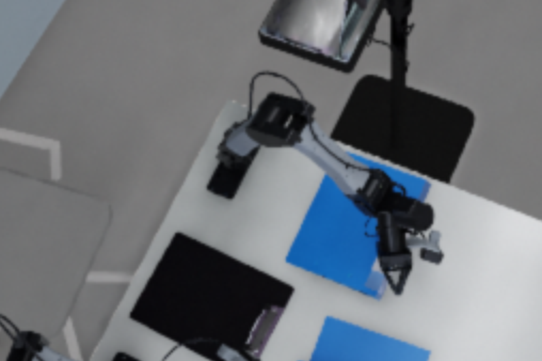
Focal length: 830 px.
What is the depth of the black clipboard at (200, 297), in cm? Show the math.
True size ≈ 31.2 cm
Edges: (151, 273), (270, 333)
Size in pixels = √((270 - 151)² + (333 - 273)²) = 133 px
Distance from the camera = focal length · true size / size in pixels = 830 · 31.2 / 133 = 194.7 cm
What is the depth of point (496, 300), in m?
1.78
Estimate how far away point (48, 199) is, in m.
2.37
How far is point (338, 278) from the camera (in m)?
1.83
